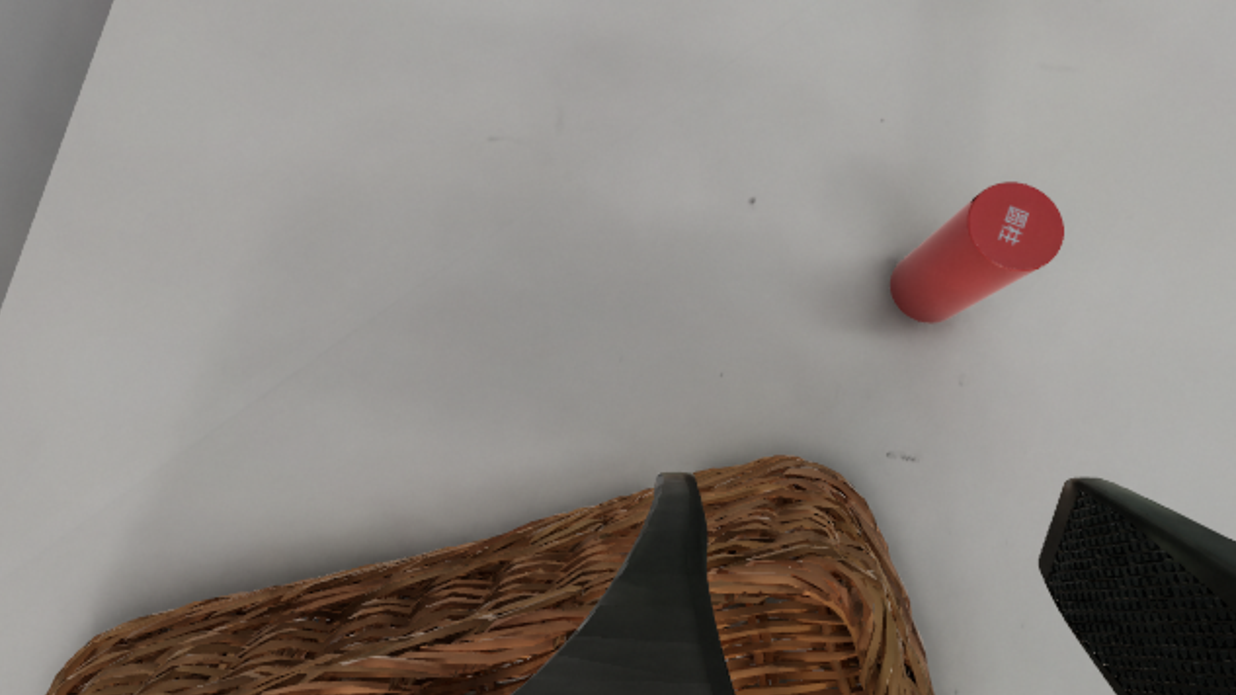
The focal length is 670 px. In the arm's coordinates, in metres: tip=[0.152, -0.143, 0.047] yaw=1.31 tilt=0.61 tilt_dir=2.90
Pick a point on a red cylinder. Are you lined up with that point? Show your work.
Red cylinder: at (947, 264)
Where the gripper would land if lowered straight down: (768, 508)
Error right in the picture: about 0.056 m
Error up in the picture: about 0.078 m
Picture right, in the arm's axes = (cos(yaw), sin(yaw)) = (cos(1.31), sin(1.31)) = (0.258, 0.966)
Picture up, in the arm's axes = (-sin(yaw), cos(yaw)) = (-0.966, 0.258)
Move = error right * picture right + error up * picture up = 0.056 * (0.258, 0.966) + 0.078 * (-0.966, 0.258) = (-0.061, 0.074) m
Target = tip + move = (0.152, -0.143) + (-0.061, 0.074) = (0.091, -0.069) m
Distance to move = sqrt((-0.061)^2 + 0.074^2) = 0.096 m
Lined up (within 0.02 m)? 0.096 >= 0.02, so no
